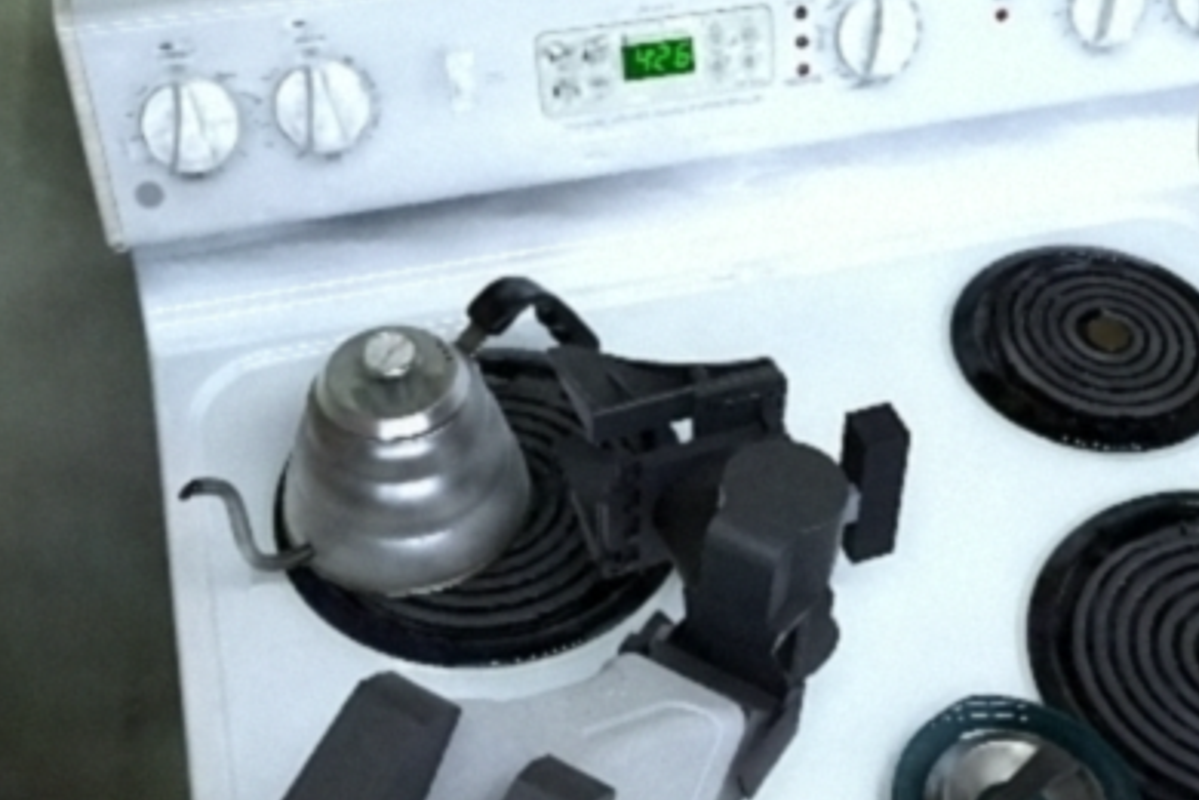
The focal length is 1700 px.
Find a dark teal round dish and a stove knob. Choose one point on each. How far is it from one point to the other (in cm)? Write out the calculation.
Dark teal round dish: at (908, 786), depth ≈ 88.1 cm
Stove knob: at (336, 96), depth ≈ 96.3 cm
Offset across the image ≈ 48.8 cm
Depth offset = 96.3 − 88.1 = 8.2 cm
Straight-line distance = √(offset across the image² + depth offset²) = √(48.8² + 8.2²) = 49.5 cm
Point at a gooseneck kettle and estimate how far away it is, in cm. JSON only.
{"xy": [373, 515], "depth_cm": 91.3}
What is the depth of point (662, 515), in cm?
84.6
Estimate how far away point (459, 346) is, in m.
0.955
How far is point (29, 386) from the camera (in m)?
1.245
